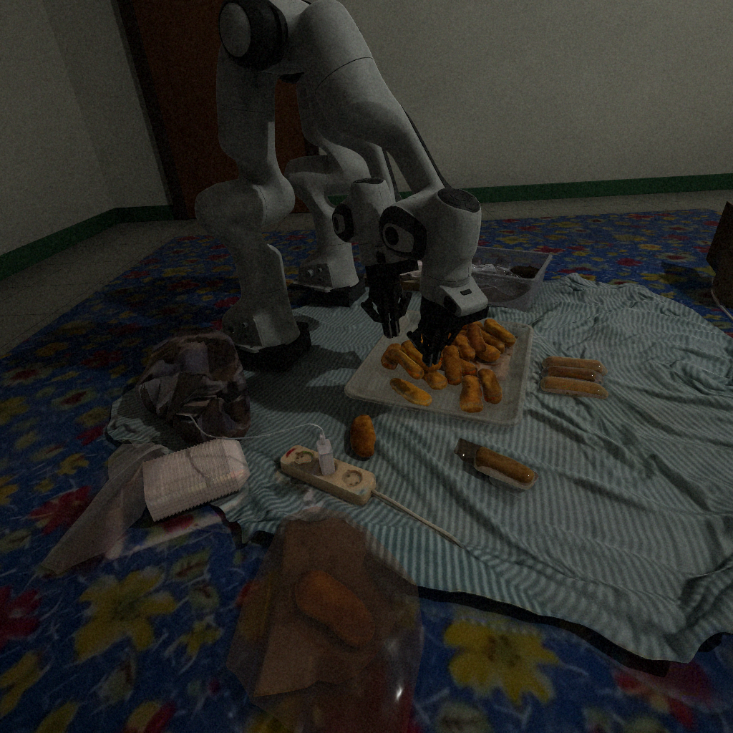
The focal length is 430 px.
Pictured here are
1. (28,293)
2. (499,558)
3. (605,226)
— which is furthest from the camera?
(605,226)

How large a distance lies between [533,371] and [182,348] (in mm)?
806

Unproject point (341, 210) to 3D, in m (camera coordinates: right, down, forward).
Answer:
(-0.057, -0.348, 0.960)

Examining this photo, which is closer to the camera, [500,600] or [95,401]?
[500,600]

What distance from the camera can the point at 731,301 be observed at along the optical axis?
1.261 metres

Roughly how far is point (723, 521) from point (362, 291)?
1121 millimetres

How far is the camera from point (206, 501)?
735 millimetres

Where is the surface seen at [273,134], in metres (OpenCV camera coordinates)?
(-0.189, -0.469, 0.871)

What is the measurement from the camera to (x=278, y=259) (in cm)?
101.3

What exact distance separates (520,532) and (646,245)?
1661 mm

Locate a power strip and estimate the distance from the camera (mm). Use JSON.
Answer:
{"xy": [344, 483], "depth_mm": 729}

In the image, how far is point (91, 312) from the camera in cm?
151.9

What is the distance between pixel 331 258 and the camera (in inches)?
53.46

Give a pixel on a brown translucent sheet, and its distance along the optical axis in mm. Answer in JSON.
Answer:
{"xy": [333, 655], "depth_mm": 508}

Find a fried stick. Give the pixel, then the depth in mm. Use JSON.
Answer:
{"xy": [515, 476], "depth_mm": 718}

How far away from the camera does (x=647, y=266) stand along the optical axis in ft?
5.234

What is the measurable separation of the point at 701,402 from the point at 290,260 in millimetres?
1537

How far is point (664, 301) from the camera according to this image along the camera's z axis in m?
1.314

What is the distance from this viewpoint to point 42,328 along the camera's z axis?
1426mm

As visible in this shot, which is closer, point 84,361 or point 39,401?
point 39,401
